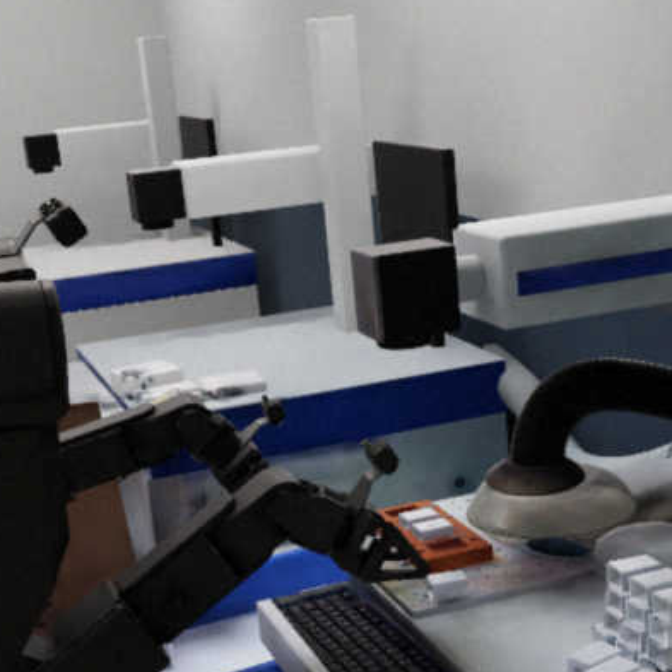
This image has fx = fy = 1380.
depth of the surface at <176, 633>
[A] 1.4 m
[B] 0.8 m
A

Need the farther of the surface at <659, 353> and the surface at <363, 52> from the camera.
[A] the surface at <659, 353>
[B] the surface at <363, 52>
B

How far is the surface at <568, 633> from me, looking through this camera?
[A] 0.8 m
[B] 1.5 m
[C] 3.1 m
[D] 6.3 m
B

